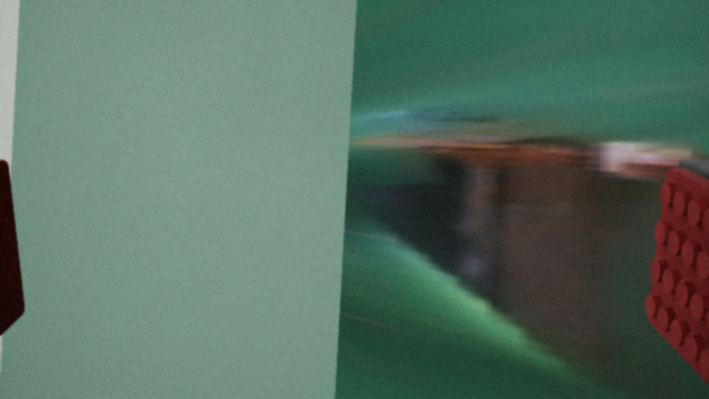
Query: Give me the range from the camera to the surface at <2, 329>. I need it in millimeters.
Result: 91 millimeters from the camera.
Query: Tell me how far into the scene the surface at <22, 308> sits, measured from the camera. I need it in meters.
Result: About 0.097 meters.
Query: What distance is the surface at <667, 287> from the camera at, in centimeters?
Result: 9.1 centimeters or so.
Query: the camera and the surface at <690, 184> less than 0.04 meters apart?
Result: No
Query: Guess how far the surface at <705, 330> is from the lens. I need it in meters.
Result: The depth is 0.083 meters.
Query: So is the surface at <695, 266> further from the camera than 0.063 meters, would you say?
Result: Yes
